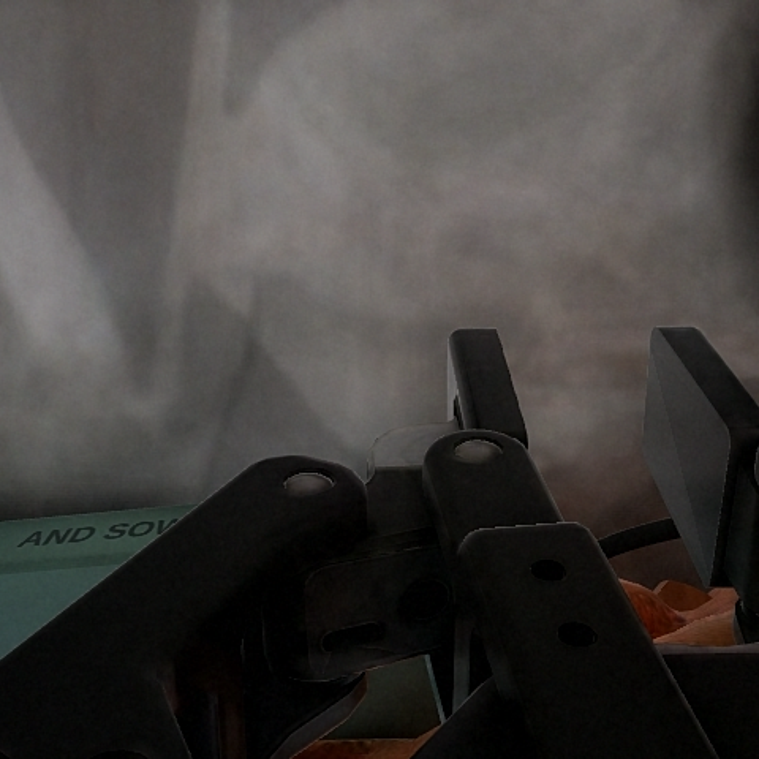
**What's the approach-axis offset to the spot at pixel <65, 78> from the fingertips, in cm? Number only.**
3.3

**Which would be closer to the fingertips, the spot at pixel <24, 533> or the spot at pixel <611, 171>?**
spot at pixel <611, 171>

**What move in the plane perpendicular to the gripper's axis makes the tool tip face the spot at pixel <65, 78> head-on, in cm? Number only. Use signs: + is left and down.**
(7.6, -4.0)

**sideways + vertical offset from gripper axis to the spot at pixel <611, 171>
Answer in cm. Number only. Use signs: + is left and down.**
(-1.2, -2.4)

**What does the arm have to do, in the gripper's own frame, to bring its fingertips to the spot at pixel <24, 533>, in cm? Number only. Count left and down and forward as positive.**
(9.4, 4.3, 3.4)

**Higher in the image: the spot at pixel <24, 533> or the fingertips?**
the fingertips

